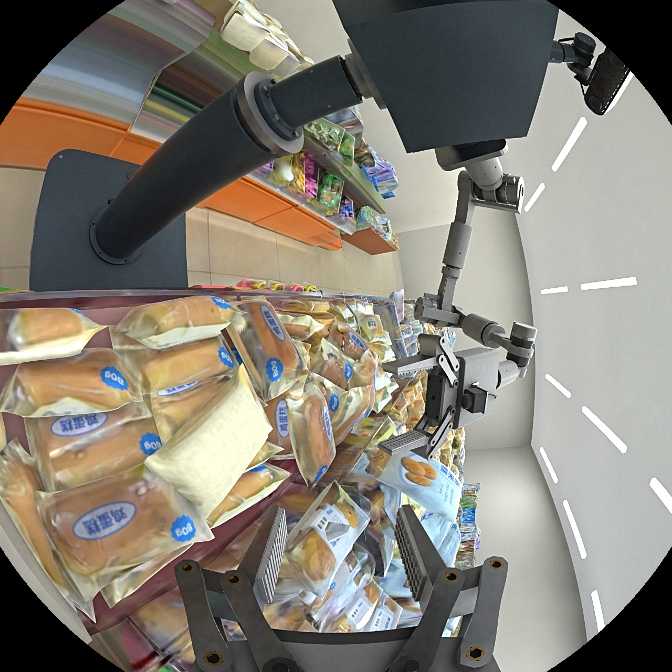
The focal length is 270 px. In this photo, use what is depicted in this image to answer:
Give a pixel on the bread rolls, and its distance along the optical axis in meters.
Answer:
[318,566], 0.226 meters

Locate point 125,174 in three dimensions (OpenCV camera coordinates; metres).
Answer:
(-0.652, -0.499, 0.561)

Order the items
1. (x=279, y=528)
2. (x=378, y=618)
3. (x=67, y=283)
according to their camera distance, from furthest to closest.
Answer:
(x=67, y=283) → (x=378, y=618) → (x=279, y=528)

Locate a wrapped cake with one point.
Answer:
(100, 376)

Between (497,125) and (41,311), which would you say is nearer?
(41,311)

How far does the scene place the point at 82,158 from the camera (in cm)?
41.4

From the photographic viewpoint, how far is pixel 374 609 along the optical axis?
281 mm

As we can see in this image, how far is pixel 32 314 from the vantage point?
11.9 cm

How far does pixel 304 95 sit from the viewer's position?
26.6 centimetres

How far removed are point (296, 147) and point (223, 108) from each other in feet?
0.445

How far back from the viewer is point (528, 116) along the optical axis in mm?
232

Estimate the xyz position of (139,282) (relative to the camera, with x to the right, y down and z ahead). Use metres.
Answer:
(-0.573, -0.156, 0.646)

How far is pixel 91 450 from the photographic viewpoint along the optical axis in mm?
149

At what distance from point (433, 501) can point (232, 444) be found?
0.291 m

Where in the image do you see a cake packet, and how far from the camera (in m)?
[96, 521], 0.109 m

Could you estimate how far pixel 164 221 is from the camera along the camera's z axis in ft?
1.534

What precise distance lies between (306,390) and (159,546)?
0.288m

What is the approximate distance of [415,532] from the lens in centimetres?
10.5

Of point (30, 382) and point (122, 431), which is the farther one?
point (122, 431)

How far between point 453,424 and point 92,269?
864mm
